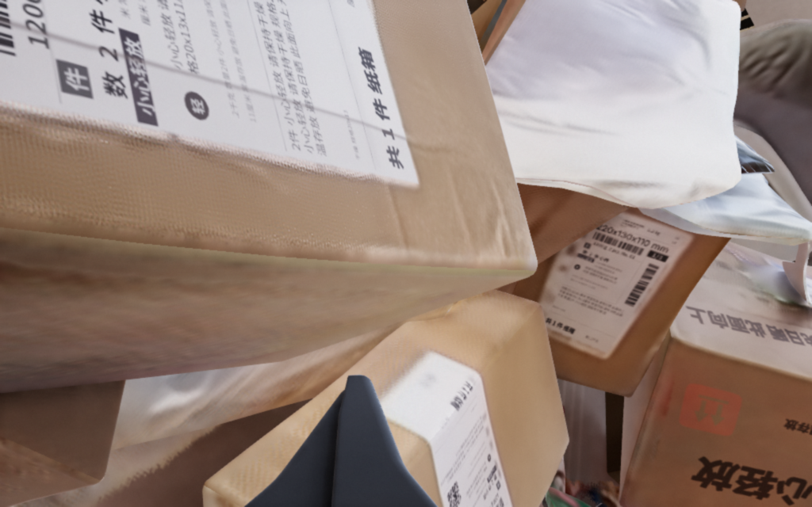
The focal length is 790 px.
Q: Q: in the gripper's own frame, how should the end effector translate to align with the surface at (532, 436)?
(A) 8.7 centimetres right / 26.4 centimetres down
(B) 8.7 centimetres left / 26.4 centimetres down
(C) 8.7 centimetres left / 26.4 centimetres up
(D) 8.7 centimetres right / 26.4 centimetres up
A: (A)
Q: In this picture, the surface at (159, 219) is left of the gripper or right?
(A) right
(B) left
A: (B)
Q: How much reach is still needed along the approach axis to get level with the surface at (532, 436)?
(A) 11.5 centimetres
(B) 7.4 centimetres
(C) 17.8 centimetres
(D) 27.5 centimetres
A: (D)
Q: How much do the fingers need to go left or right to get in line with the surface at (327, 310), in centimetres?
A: 1.2 centimetres left
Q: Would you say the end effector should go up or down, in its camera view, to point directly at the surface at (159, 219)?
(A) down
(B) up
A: (B)
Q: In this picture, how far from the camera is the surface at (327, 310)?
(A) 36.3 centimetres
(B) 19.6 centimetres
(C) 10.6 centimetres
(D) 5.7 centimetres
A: (B)
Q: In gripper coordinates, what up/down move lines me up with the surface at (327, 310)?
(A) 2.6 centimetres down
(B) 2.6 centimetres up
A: (A)
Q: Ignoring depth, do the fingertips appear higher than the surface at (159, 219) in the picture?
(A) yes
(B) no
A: (B)
